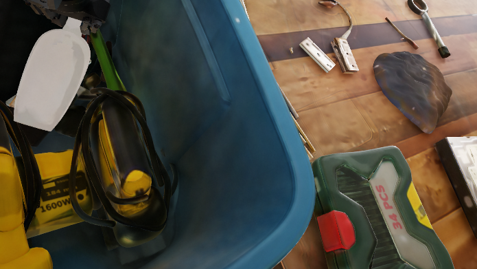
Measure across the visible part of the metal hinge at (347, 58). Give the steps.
Real size: about 6.6 cm
Opposite edges: (338, 37), (353, 72)
Size in the image = sqrt((353 - 338)^2 + (72 - 37)^2) = 38 px
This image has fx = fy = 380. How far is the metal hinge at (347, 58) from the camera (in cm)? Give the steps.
Depth = focal length * real size / size in the image = 380 * 6.6 / 38 = 66.0 cm
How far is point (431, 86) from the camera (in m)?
0.65
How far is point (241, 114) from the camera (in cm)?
41.2
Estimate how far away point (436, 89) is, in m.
0.65
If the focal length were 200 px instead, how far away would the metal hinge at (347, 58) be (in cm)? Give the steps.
Depth = focal length * real size / size in the image = 200 * 6.6 / 38 = 34.7 cm
